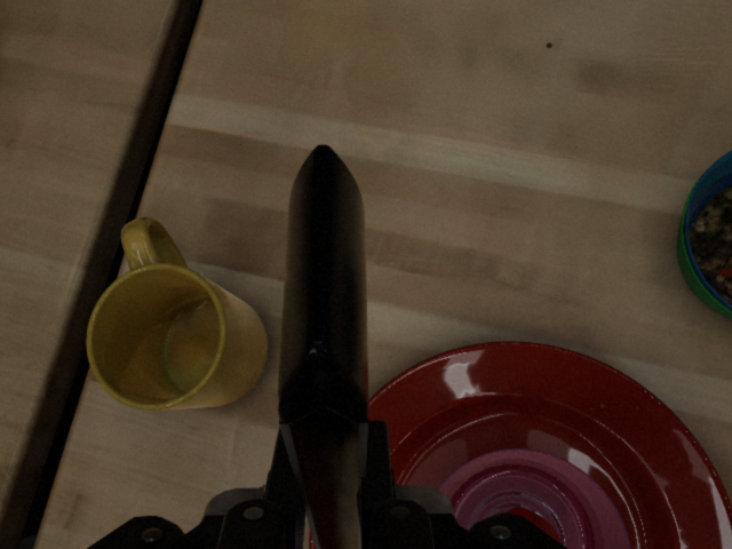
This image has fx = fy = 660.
nearer the camera, pixel (251,128) or pixel (621,382) ... Pixel (621,382)
farther target (the yellow cup at (134,335), pixel (96,185)) ... Pixel (96,185)
pixel (527,350) distance from viewpoint ... 43 centimeters
